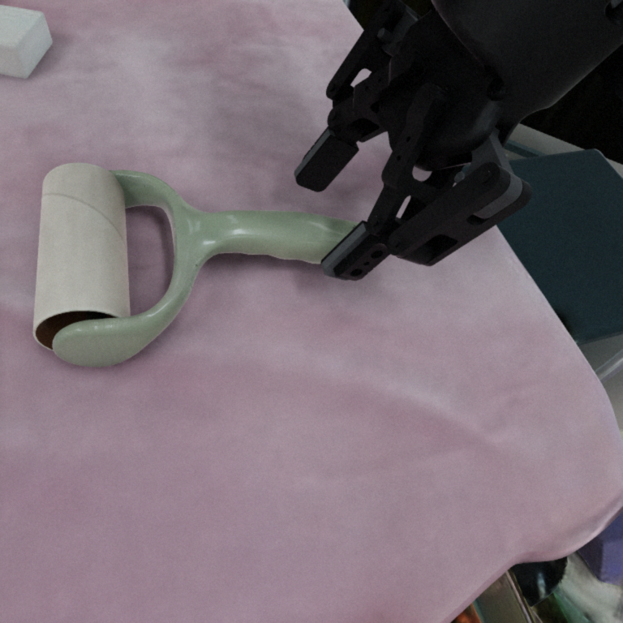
more distant of the surface at <564, 219> / the paper roll seen at <76, 222>: The surface at <564, 219>
viewer distance to the surface at <595, 27>: 18 cm
extra depth of the surface at <204, 246> over the surface at <490, 0>: 9 cm
viewer distance to the surface at <84, 226>: 25 cm
the surface at <57, 195> z-depth: 26 cm
